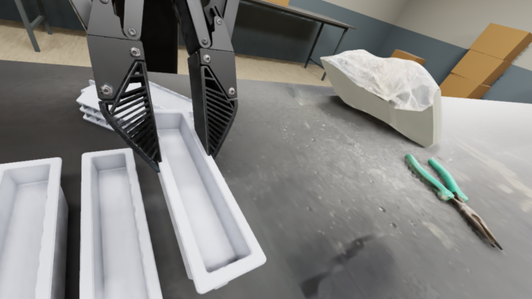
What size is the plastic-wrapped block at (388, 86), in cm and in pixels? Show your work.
Real span ~ 23.7 cm
Opposite edges: (332, 55), (442, 116)
Span in pixels = sqrt((442 - 332)**2 + (116 - 55)**2) = 126 px
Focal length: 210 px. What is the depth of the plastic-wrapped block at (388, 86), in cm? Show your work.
Distance = focal length * real span / span in pixels = 210 * 23.7 / 126 = 39.5 cm
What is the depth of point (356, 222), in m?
0.23
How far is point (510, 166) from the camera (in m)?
0.48
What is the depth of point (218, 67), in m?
0.13
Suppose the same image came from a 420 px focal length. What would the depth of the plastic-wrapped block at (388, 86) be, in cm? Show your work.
Distance = focal length * real span / span in pixels = 420 * 23.7 / 126 = 79.0 cm
